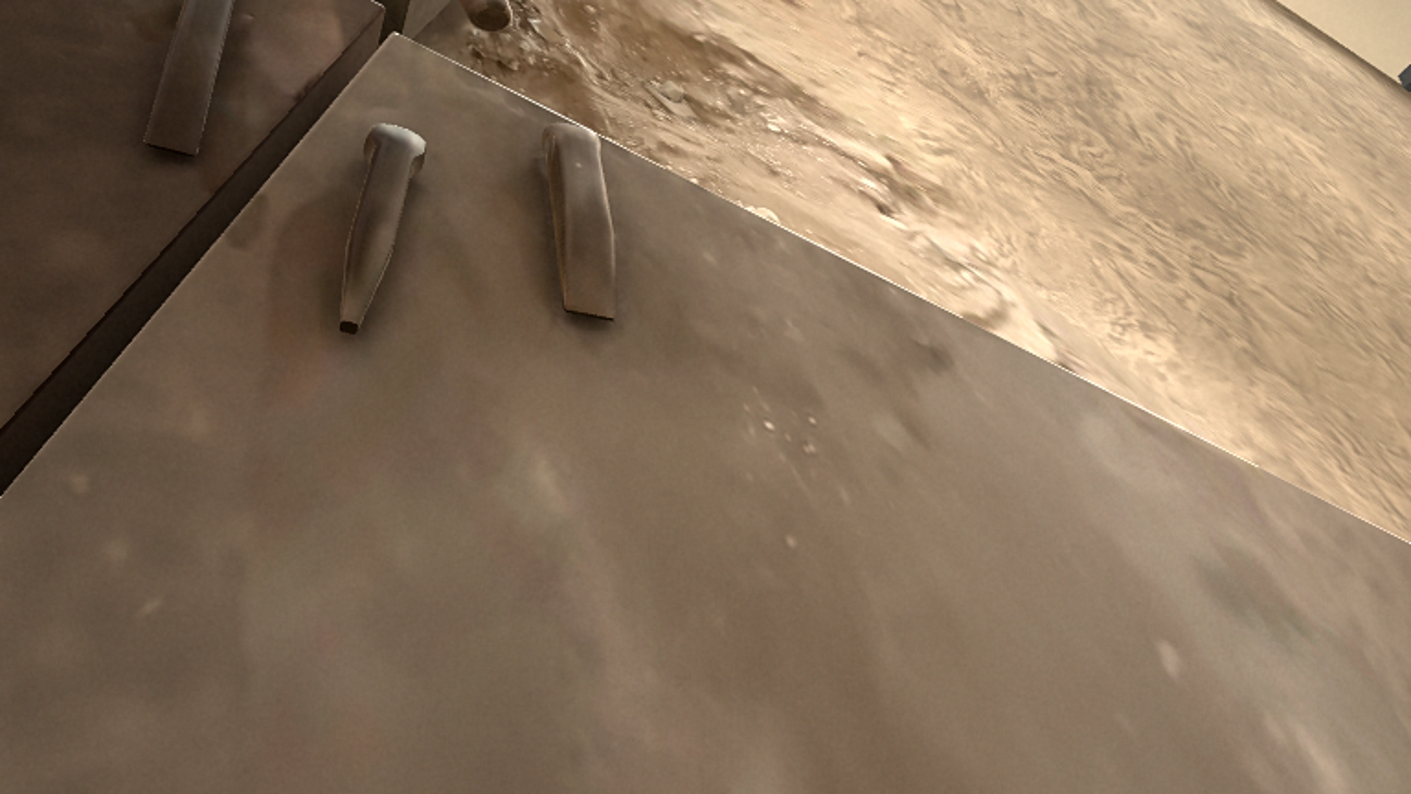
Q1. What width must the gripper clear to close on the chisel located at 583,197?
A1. 0.025 m

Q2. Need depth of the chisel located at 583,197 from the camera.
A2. 0.422 m

